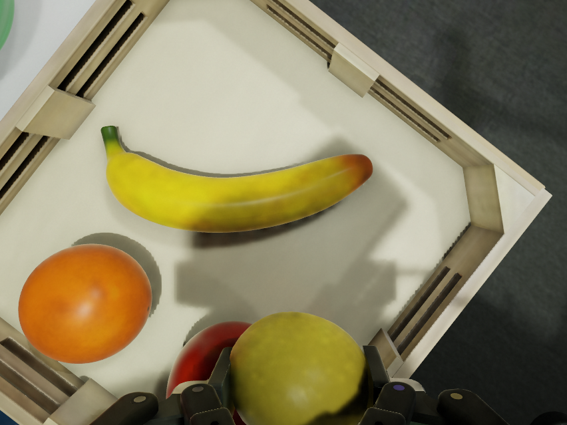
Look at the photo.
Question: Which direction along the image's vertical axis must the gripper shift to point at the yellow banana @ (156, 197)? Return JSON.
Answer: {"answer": "up"}

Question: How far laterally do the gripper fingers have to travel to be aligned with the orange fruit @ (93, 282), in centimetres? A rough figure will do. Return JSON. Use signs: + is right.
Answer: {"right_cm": -12}

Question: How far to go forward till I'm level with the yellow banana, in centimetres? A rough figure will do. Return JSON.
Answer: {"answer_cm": 6}

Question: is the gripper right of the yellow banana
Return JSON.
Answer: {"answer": true}

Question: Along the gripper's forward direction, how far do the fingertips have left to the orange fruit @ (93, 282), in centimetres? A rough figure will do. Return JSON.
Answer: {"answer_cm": 4}

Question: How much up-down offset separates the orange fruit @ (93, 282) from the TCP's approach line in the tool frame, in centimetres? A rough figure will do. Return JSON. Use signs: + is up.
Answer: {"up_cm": 3}

